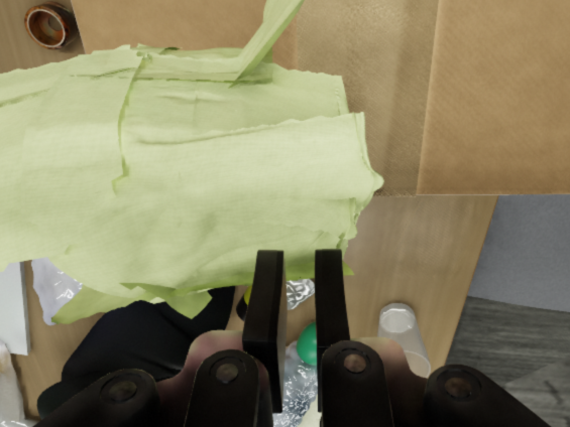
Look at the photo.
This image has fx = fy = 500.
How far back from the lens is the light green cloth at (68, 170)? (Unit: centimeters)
~15.5 cm.
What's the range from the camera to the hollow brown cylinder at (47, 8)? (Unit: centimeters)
~56.5 cm.
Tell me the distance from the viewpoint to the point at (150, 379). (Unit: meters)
~0.096 m.
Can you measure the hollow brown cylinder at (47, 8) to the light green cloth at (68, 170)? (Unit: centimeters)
~50.0 cm.
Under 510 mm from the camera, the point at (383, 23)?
Yes.
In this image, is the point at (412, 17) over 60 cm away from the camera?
No.
